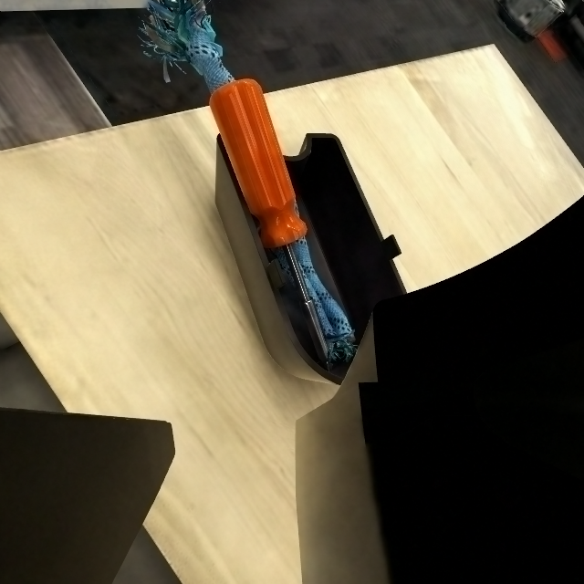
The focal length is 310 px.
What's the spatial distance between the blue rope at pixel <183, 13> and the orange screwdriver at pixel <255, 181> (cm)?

8.9

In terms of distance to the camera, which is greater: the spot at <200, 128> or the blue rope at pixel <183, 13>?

spot at <200, 128>

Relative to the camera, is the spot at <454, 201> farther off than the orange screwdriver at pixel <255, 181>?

yes

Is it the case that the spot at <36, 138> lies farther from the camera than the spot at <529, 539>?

yes

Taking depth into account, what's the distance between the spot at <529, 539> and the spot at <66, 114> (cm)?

147.4

